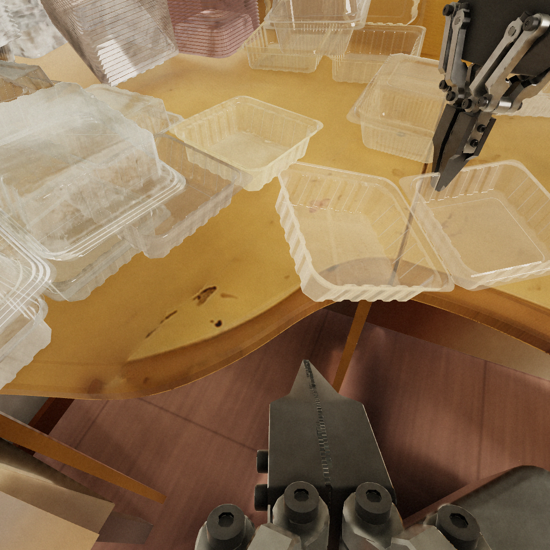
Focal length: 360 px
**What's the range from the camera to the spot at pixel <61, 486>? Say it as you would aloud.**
forty centimetres

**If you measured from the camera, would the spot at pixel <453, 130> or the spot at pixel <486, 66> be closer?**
the spot at pixel <486, 66>

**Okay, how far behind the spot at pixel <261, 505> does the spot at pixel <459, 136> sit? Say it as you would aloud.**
eighteen centimetres

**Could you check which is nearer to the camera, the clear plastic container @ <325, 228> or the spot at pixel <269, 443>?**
the spot at pixel <269, 443>

